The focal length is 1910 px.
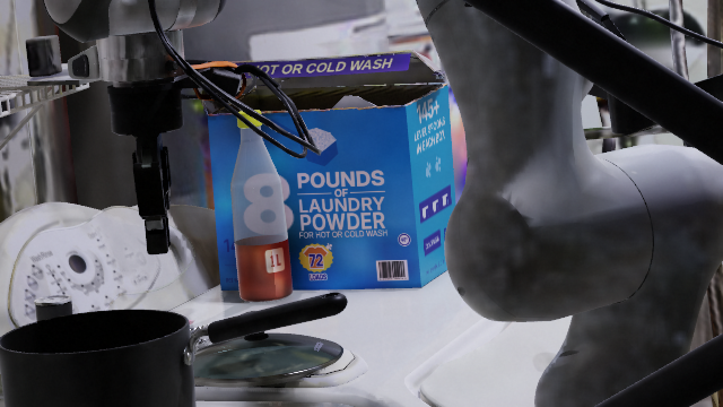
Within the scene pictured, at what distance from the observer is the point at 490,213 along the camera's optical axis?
1.31 metres

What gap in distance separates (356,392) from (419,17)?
3.736ft

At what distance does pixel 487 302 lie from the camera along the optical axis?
52.22 inches

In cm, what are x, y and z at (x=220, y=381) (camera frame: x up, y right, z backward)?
(-18.8, -14.9, -202.3)

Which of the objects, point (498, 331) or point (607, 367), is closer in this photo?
point (607, 367)

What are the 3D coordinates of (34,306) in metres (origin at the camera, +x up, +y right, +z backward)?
(-0.121, -0.381, -2.230)

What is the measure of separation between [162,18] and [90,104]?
1933 millimetres

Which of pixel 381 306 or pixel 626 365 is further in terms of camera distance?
pixel 381 306

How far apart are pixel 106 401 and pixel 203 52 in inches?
51.95

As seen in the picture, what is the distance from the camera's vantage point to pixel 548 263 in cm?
130.6

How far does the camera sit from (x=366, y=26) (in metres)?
2.98

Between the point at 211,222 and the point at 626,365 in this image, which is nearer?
the point at 626,365

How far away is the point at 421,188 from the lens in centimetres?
248.3

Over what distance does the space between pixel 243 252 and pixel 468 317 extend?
13.22 inches

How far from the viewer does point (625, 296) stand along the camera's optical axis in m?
1.38

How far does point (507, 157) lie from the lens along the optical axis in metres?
1.35

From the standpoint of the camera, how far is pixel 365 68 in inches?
96.59
